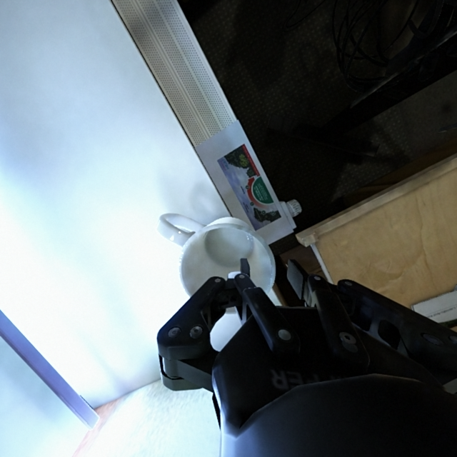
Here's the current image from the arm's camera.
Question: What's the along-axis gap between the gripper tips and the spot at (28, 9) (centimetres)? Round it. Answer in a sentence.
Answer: The forward distance from the fingertips along the approach axis to the spot at (28, 9) is 8 centimetres.

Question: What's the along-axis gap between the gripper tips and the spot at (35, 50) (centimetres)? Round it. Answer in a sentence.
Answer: The forward distance from the fingertips along the approach axis to the spot at (35, 50) is 8 centimetres.

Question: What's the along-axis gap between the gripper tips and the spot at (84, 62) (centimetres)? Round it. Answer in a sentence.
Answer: The forward distance from the fingertips along the approach axis to the spot at (84, 62) is 8 centimetres.

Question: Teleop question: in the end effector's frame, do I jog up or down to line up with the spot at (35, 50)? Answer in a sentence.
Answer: To aim directly at the spot at (35, 50), the end effector must shift, in its own frame, up.

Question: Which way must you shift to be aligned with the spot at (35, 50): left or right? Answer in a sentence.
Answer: To line up with the spot at (35, 50), the gripper must shift left.

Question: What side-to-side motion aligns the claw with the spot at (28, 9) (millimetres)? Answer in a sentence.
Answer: Measured sideways from the fingers, the position of the spot at (28, 9) is 297 millimetres to the left.

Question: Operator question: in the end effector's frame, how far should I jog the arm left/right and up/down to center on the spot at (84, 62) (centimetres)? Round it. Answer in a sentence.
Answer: In gripper coordinates, pointing the fingers straight at the spot at (84, 62) calls for a shift of 23 centimetres to the left and 24 centimetres up.

